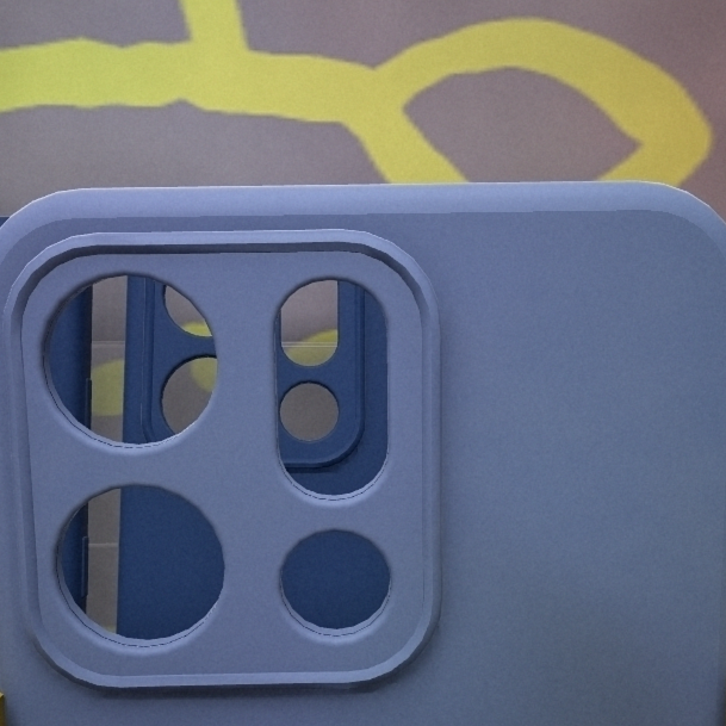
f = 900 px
how far away is the surface at [332, 379] from the camera in this shot

0.163 metres

Distance from the surface at [447, 689] to the surface at [639, 696]?

0.019 metres

dist the surface at [168, 608] to the surface at [332, 379]?

0.049 metres

